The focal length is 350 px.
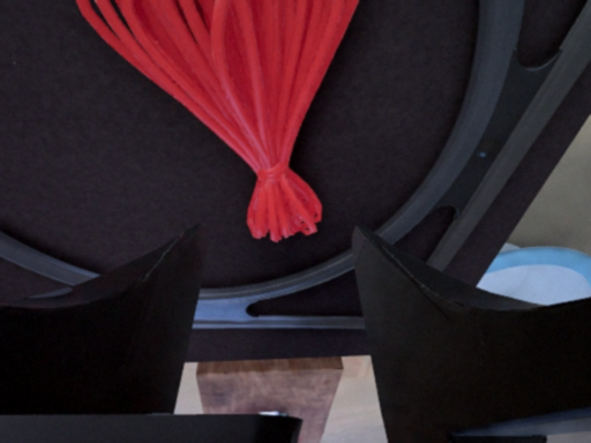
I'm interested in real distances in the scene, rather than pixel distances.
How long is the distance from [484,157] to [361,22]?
0.287 ft

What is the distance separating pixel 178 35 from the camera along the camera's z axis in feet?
0.36

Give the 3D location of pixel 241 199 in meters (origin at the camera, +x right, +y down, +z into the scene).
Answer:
(-0.028, -0.012, 0.181)

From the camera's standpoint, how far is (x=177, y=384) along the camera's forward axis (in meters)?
0.12

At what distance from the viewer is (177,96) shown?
125 millimetres

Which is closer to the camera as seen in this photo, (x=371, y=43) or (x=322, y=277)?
(x=371, y=43)

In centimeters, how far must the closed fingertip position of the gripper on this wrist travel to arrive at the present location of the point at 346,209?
6.0

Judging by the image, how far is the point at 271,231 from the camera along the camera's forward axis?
16.3cm

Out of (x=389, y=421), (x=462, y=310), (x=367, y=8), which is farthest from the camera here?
(x=367, y=8)

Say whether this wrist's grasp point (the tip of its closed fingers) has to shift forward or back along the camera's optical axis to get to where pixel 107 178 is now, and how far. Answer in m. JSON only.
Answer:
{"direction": "forward", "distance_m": 0.023}

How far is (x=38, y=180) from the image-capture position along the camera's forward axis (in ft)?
0.54

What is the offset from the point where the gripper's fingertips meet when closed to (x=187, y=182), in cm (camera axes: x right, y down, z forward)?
(-4.7, -1.9, 2.8)

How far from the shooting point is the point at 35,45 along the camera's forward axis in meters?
0.13

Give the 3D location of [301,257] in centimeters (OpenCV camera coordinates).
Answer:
(0.4, 2.3, 21.5)

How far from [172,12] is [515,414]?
0.13m

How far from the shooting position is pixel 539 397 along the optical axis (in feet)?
0.15

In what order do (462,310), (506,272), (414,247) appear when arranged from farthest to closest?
(506,272) → (414,247) → (462,310)

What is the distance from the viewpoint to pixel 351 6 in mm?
114

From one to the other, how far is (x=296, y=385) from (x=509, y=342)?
409mm

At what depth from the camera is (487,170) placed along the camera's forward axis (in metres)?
0.17

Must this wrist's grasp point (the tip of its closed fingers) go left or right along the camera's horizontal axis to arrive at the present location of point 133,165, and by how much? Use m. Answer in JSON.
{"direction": "left", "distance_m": 0.070}

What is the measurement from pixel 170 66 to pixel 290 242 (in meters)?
0.12

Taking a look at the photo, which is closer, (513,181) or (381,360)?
(381,360)

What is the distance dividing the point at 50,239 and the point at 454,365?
8.04 inches

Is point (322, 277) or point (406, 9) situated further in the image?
point (322, 277)

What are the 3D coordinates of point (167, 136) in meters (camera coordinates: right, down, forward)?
(-0.057, -0.038, 0.155)

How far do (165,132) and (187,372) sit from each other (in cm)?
98.8
